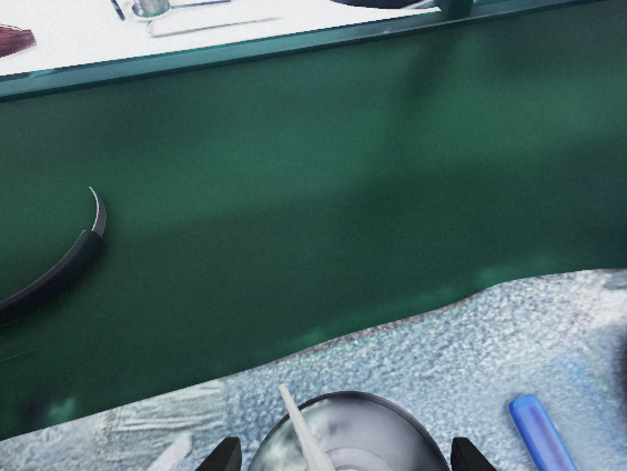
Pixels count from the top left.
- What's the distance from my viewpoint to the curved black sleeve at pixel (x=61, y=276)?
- 0.340m
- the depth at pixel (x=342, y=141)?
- 0.423m
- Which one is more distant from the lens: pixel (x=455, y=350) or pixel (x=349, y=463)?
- pixel (x=455, y=350)
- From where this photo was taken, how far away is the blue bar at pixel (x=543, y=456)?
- 0.229m
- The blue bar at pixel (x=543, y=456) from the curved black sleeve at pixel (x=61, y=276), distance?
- 0.408m
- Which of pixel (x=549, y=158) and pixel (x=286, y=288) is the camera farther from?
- pixel (x=549, y=158)
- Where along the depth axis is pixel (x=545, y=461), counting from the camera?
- 0.227m
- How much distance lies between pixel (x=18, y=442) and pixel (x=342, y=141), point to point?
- 0.384m
